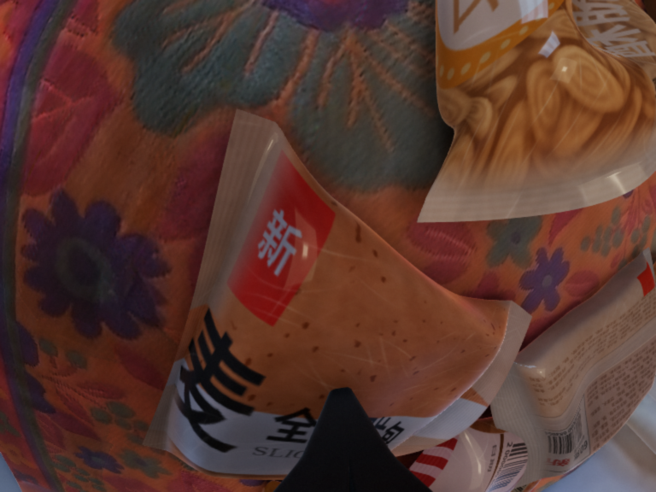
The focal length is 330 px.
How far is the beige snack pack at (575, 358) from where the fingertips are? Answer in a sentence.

The separation between the fingertips and the beige snack pack at (575, 358) measures 0.123 meters.

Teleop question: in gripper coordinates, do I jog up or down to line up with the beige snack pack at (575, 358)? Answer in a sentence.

In gripper coordinates, the vertical direction toward the beige snack pack at (575, 358) is down.

